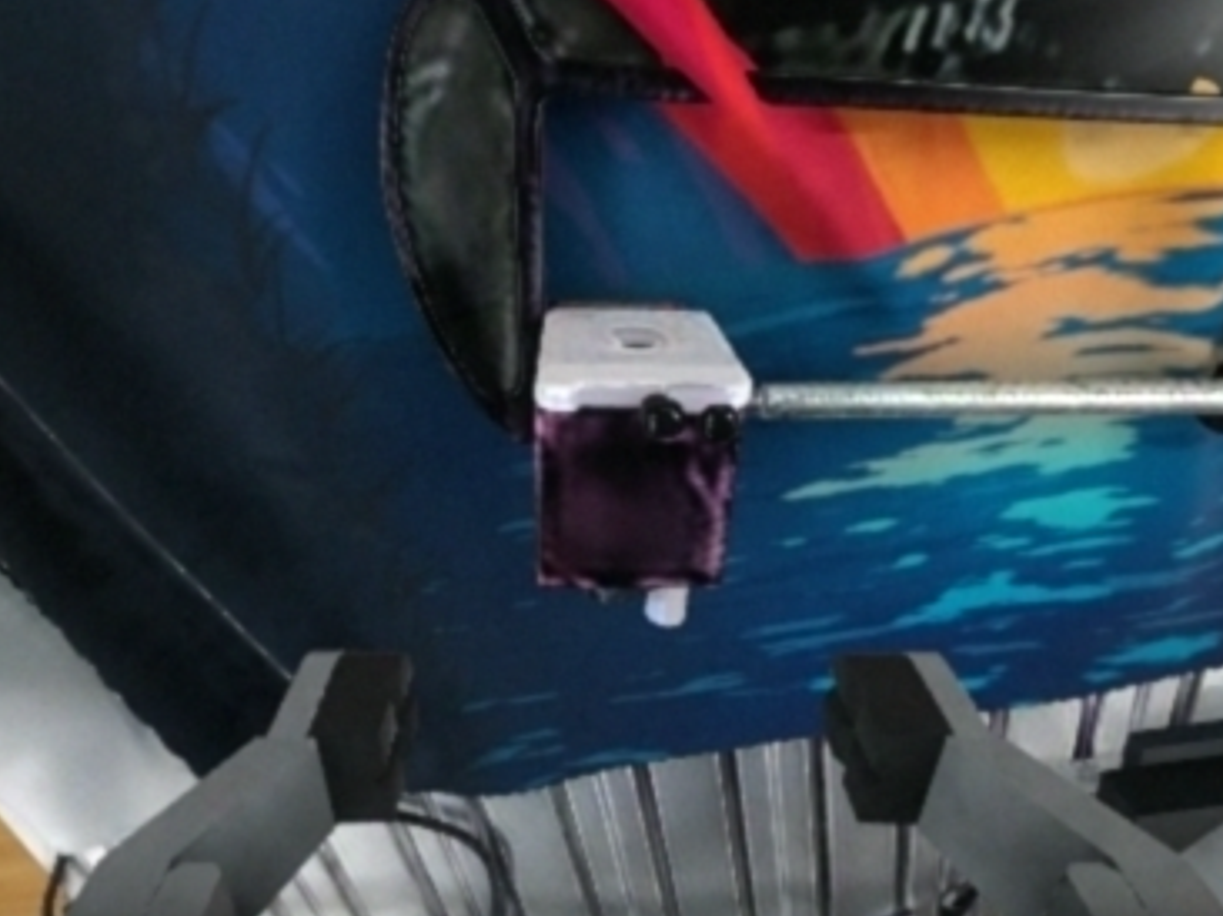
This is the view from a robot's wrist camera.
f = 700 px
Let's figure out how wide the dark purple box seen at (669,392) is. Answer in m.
0.044
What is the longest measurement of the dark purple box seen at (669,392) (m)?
0.090
